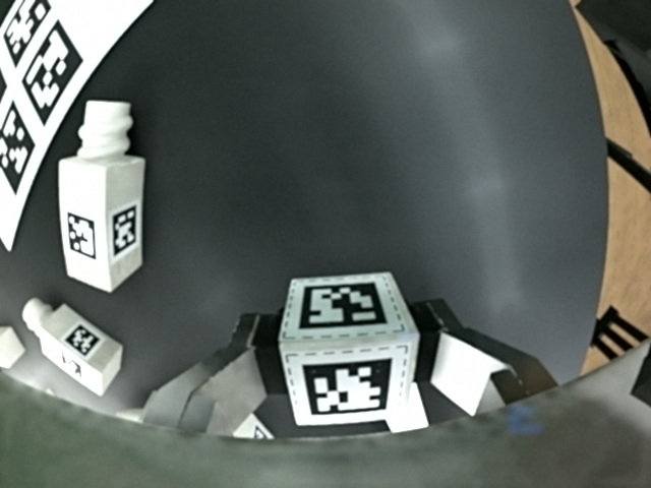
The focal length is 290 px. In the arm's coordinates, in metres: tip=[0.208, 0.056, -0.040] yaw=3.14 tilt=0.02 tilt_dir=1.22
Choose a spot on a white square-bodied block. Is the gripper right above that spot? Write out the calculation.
White square-bodied block: at (99, 246)
Where the gripper would land: (336, 255)
Error right in the image ≈ -0.099 m
Error up in the image ≈ 0.024 m
Image right, in the arm's axes = (cos(yaw), sin(yaw)) = (cos(3.14), sin(3.14)) = (-1.000, 0.002)
Image up, in the arm's axes = (-sin(yaw), cos(yaw)) = (-0.002, -1.000)
Move = error right × image right + error up × image up = -0.099 × (-1.000, 0.002) + 0.024 × (-0.002, -1.000) = (0.099, -0.024) m
Goal = tip + move = (0.208, 0.056) + (0.099, -0.024) = (0.307, 0.032) m
Distance to move = √(0.099² + (-0.024)²) = 0.102 m
Lined up (within 0.02 m)? 0.102 ≥ 0.02, so no
